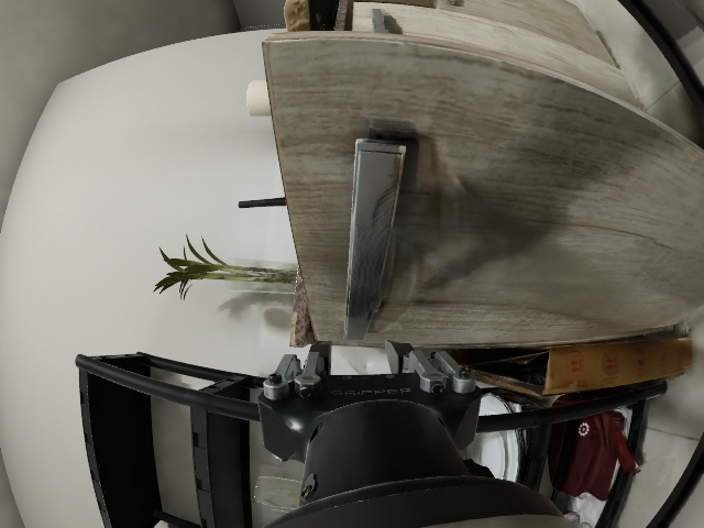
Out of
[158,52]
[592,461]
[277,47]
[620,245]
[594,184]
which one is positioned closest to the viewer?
[277,47]

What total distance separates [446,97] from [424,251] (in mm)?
113

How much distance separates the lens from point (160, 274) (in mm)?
783

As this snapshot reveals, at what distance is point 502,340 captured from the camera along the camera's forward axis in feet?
1.185

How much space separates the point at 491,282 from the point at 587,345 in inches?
13.79

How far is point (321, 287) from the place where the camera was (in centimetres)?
25.4

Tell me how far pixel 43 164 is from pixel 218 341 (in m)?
1.307

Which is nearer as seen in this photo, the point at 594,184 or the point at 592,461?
the point at 594,184

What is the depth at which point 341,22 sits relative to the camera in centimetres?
44.6

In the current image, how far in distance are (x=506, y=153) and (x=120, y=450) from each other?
1004mm

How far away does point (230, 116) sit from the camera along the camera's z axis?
88.2cm

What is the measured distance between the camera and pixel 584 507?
48.4 cm

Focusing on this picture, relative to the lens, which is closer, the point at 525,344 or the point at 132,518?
the point at 525,344

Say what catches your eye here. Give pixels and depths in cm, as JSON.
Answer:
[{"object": "clear glass vase", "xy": [286, 276], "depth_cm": 63.7}, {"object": "green plant stems", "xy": [173, 278], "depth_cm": 64.2}]

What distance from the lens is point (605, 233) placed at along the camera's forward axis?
177 millimetres

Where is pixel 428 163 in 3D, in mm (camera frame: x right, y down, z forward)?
(39, -51, 145)

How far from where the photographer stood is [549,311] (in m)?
0.289

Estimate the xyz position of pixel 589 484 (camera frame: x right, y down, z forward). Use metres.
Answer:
(0.581, 0.540, 0.442)
